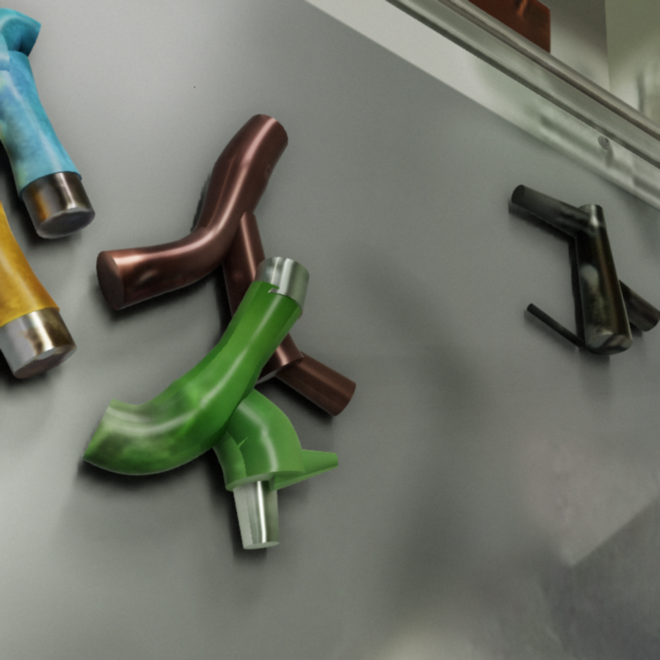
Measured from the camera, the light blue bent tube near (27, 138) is 30.8 centimeters away.
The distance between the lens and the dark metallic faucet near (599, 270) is 46.4 centimeters.
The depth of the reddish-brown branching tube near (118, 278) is 30.7 centimeters.
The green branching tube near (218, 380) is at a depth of 29.6 centimeters.
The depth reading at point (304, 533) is 32.7 centimeters.
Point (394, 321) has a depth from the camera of 39.6 centimeters.
